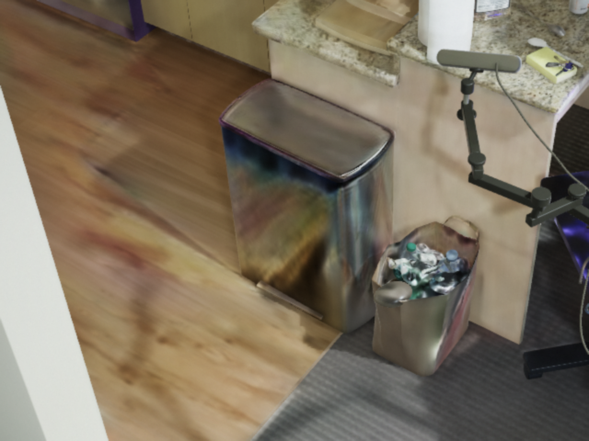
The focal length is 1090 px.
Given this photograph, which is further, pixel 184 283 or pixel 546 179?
pixel 184 283

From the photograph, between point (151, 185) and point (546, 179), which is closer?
point (546, 179)

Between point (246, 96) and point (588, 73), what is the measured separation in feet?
3.313

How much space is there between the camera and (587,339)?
11.021ft

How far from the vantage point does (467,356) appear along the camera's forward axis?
333.6 cm

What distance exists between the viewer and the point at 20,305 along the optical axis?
205.3 centimetres

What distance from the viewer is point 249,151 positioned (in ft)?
10.337

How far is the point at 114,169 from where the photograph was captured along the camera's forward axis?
4035 millimetres

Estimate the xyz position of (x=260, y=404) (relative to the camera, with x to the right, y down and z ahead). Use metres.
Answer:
(-0.100, 0.550, 3.250)

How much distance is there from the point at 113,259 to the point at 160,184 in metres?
0.391

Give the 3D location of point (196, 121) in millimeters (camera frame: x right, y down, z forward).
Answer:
(-378, -382, 4207)

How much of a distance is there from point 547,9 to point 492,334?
1.032 meters

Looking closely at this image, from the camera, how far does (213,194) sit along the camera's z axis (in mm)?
3911

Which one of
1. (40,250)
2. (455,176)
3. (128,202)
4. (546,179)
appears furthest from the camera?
(128,202)

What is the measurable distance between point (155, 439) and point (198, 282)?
0.618m

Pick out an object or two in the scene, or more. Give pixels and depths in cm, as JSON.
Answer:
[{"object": "trash can", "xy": [336, 175], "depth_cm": 296.7}, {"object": "container", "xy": [396, 291], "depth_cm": 301.9}, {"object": "crushed bottle", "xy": [461, 265], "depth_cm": 316.2}, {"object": "yellow sponge", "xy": [541, 58], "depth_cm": 275.3}]

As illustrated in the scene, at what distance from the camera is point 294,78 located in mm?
3231

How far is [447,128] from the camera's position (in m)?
2.968
